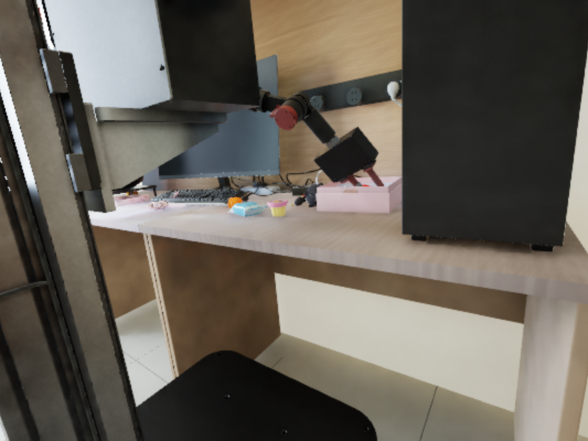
<question>Can you tell me which is farther away, the computer tower at pixel (x=463, y=139) or the pink box at pixel (x=377, y=204)?</question>
<answer>the pink box</answer>
<question>Along the viewing direction, how far away is the black keyboard at pixel (x=222, y=195) (inches)?</question>
<answer>43.3 in</answer>
<question>From the camera, how far is the spot at (x=396, y=244) (inches)?</question>
<answer>21.2 in</answer>
<question>Let me check the distance from the spot at (x=233, y=68) to the pink box at pixel (x=377, y=204). Use inches.</question>
<answer>19.4 in</answer>
<question>Depth check: which is nearer the camera, the spot at (x=20, y=101) or the spot at (x=560, y=215)?</question>
<answer>the spot at (x=20, y=101)</answer>
<question>I'd like the distance from the camera to the spot at (x=177, y=44). Use inches.</question>
<answer>13.4 in</answer>
<question>Distance from camera to the spot at (x=233, y=68): does it exceed 8 in?</question>
<answer>yes</answer>
<question>Does the spot at (x=178, y=60) lie beyond 30 in of the camera?</question>
<answer>no</answer>
